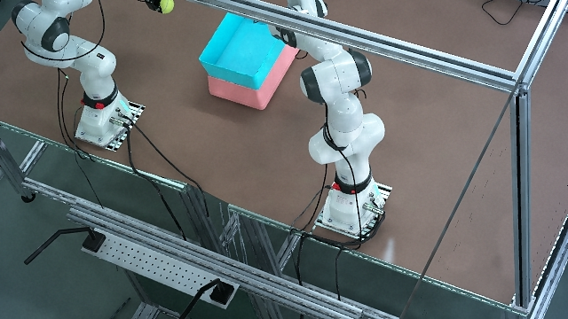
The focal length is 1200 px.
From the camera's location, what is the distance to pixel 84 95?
14.580 ft

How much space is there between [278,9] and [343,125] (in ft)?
2.06

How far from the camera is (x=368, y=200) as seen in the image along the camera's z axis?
4.09 meters

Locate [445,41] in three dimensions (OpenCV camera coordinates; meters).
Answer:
(0.604, -0.444, 4.492)

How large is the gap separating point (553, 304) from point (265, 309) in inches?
45.93

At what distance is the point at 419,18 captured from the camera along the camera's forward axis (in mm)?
4574

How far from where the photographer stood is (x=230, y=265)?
13.531 feet

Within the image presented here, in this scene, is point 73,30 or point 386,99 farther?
point 73,30

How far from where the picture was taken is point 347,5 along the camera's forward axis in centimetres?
466.9

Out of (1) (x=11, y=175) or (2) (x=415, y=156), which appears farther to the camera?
(1) (x=11, y=175)

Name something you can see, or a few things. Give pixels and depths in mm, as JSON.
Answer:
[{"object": "pink bin", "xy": [266, 93], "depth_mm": 4447}, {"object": "perforated metal plate", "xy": [177, 271], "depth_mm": 4126}]

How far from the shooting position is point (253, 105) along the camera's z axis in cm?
446.3

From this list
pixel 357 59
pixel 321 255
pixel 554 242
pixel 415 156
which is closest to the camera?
pixel 357 59

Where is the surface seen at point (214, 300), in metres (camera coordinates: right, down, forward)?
(-0.234, 0.476, 4.030)

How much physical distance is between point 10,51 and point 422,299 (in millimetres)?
1932

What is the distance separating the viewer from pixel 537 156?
4.15 meters

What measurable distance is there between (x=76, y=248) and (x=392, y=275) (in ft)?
4.50

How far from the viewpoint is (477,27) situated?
450.3 centimetres
